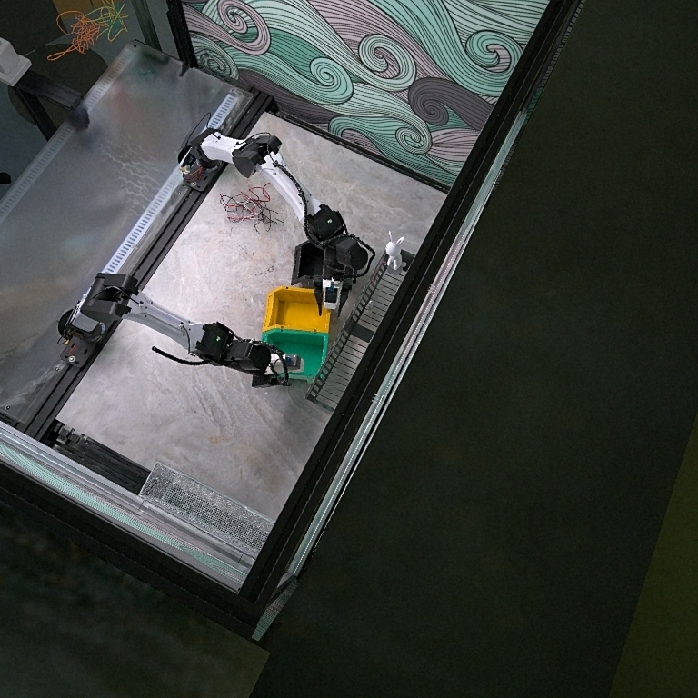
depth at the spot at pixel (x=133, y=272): 1.72 metres
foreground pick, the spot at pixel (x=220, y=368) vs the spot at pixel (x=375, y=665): the spot at pixel (x=220, y=368)
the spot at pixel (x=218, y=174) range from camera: 1.83 metres
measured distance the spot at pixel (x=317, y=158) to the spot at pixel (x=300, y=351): 0.62 metres
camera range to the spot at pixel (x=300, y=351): 1.66 metres
